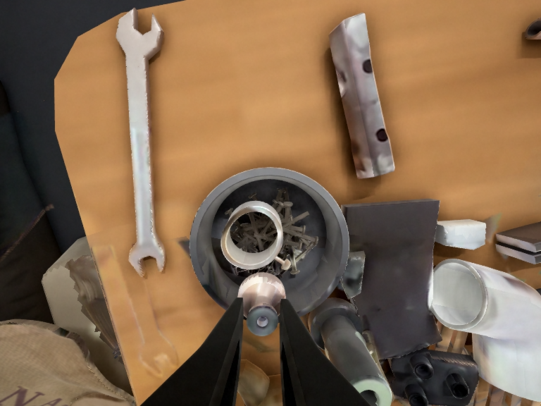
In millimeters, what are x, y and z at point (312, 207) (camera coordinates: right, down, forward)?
(23, 3, 134)

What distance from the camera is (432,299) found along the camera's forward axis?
137 mm

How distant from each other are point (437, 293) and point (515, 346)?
0.119ft

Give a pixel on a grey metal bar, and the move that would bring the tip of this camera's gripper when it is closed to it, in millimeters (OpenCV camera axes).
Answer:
(366,101), offset (49, -92, 14)

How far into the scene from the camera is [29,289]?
320 mm

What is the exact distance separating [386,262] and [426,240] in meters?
0.02

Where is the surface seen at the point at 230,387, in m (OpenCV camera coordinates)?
(-0.013, 0.060, 0.079)

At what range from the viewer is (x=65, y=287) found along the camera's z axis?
27.1 cm

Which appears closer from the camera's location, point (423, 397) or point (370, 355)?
point (370, 355)

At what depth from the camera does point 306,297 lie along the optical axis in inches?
4.94

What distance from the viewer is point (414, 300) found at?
0.14 meters

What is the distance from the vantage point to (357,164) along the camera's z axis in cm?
12.5

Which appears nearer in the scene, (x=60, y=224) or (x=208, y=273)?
(x=208, y=273)

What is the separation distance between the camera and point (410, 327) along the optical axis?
0.455ft

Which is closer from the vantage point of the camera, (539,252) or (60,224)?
(539,252)

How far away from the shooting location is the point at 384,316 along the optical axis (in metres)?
0.14

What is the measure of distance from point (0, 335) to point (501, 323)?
370mm

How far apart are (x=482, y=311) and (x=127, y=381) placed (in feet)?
1.19

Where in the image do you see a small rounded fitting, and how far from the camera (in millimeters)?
[263,290], 104 millimeters

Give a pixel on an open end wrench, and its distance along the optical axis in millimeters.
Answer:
(152, 244), 136 millimeters
